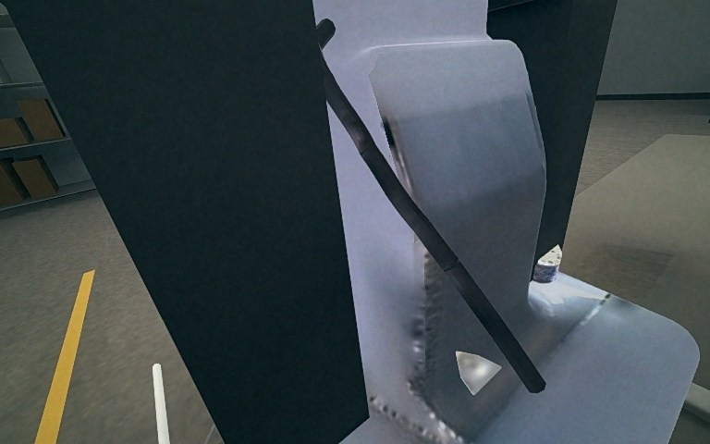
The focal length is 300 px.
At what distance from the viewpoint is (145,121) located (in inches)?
6.11

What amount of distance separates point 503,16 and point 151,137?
48.3cm

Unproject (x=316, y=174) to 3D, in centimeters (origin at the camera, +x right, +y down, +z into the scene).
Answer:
(-2.8, -3.5, 22.3)

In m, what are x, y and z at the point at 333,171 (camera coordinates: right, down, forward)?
(-0.017, -0.039, 0.231)

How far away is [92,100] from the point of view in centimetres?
14.1

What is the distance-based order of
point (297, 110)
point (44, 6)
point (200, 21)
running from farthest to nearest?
point (297, 110) > point (200, 21) > point (44, 6)

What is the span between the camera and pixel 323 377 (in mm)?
294

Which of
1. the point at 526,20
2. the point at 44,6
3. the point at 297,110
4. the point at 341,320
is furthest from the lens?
the point at 526,20

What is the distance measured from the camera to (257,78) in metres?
0.18

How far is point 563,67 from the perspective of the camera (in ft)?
1.29

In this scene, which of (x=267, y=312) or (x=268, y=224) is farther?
(x=267, y=312)

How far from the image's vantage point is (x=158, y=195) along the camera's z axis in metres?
0.17

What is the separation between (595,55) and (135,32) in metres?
0.56

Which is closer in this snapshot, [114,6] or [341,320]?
[114,6]

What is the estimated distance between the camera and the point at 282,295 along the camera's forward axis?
9.34 inches

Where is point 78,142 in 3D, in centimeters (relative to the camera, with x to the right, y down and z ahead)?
(-13.1, -3.7, 14.3)

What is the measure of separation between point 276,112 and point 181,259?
0.358 ft

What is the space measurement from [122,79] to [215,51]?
0.156 feet

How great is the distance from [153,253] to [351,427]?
0.30 metres

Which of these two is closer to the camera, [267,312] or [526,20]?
[267,312]

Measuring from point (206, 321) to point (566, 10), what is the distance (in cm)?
51.3

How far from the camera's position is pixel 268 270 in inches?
8.79

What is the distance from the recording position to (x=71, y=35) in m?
0.13
